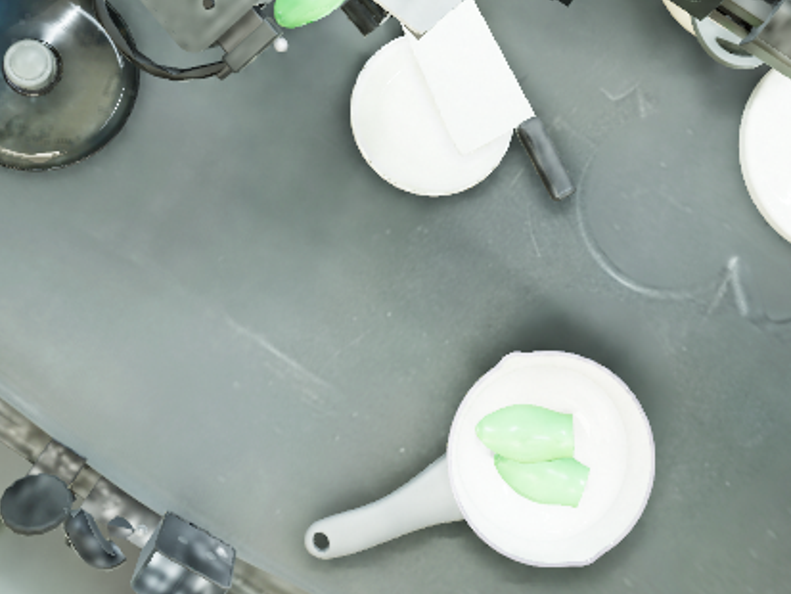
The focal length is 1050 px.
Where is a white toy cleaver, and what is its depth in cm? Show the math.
Position in the image: (456, 62)
Opposite edges: (448, 129), (522, 90)
Size in the image = sqrt((522 - 448)^2 + (129 - 90)^2) = 84 px
Physical size ≈ 5.2 cm
Depth = focal length * physical size / size in the image = 1050 * 5.2 / 84 = 65.0 cm
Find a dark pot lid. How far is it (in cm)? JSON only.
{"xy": [10, 94], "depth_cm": 59.0}
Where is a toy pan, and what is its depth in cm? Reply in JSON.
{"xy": [491, 502], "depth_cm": 61.4}
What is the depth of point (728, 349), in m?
0.652
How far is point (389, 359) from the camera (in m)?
0.621
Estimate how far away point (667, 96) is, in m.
0.665
